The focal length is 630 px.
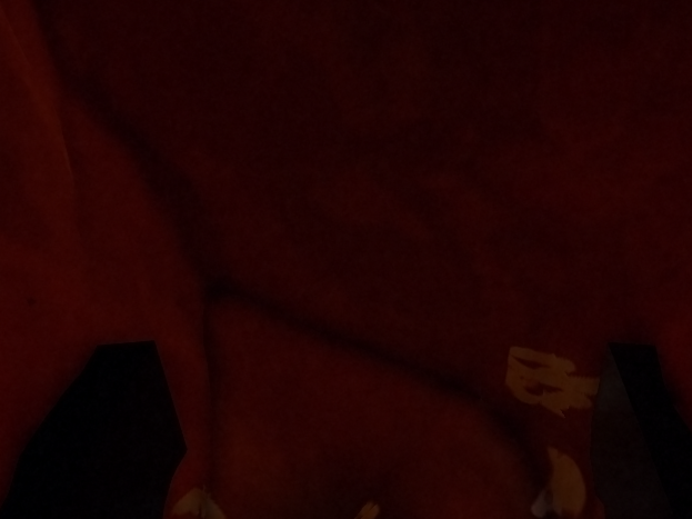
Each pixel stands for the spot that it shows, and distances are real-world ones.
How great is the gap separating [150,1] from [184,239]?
1.39 inches

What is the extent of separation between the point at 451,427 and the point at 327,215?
1.48 inches

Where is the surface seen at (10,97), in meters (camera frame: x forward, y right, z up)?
(0.073, -0.035, 0.017)

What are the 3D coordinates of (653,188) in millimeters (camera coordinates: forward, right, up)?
(67, 34, 8)

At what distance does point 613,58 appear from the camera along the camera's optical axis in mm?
63

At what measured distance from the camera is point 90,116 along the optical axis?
0.093 m

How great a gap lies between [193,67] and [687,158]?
0.202ft

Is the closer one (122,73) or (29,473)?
(29,473)

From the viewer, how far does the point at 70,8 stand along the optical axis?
0.287 ft

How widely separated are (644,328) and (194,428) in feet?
0.200

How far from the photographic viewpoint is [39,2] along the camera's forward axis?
86 mm

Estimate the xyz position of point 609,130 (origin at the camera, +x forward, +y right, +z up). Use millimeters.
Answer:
(66, 29, 14)

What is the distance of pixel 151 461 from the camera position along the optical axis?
0.076m

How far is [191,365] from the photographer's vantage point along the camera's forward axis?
9.4 centimetres

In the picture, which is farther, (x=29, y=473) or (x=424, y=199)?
(x=424, y=199)

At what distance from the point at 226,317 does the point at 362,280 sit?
2.6 centimetres

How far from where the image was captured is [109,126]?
0.095 m

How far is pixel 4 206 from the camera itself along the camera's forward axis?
68mm

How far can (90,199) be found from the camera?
0.087 metres

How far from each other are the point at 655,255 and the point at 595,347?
0.050 ft
